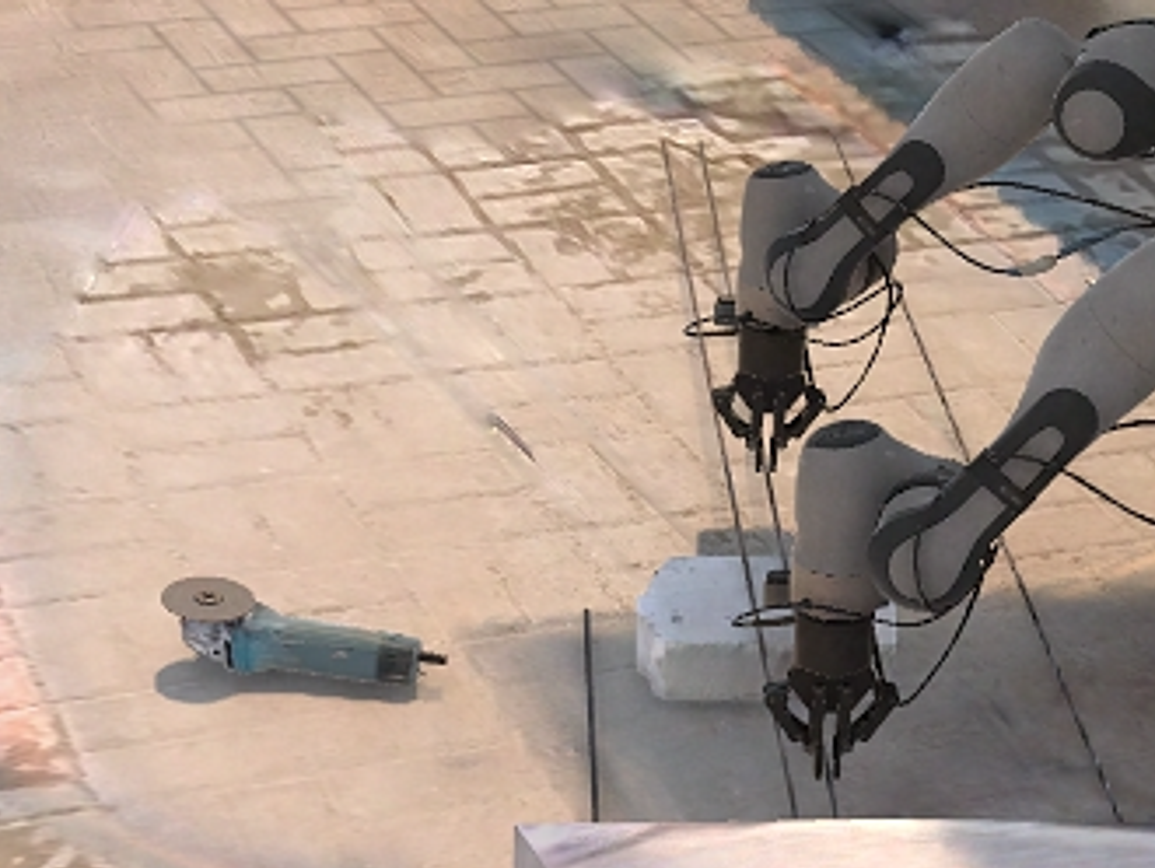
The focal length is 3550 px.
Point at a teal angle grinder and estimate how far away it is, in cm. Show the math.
Location: (365, 652)
Opposite edges: (161, 604), (413, 682)
Size in the image = √((413 - 161)² + (682 - 604)²) = 264 px
Real size ≈ 27.3 cm
Depth = focal length · real size / size in the image = 3550 · 27.3 / 264 = 367.1 cm
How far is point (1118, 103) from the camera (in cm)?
359.6
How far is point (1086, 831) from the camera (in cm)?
299.6
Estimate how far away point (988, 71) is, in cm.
370.0
